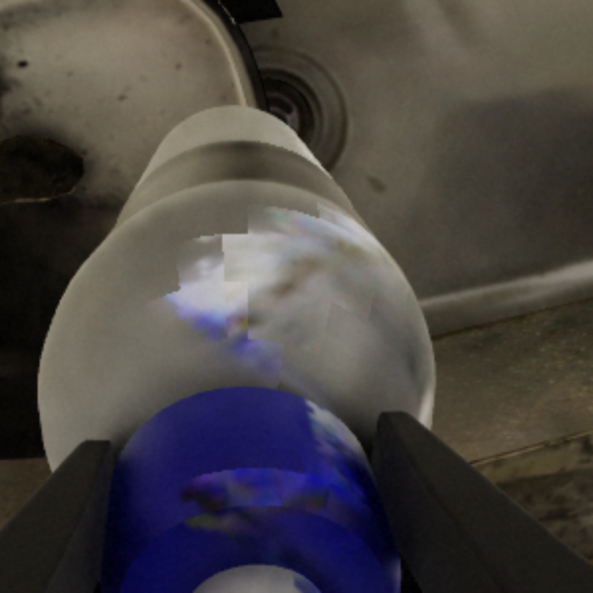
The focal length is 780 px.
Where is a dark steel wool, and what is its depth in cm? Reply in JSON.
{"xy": [6, 175], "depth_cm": 42.7}
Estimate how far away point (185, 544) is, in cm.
6.3
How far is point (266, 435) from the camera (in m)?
0.069
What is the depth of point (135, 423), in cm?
8.1
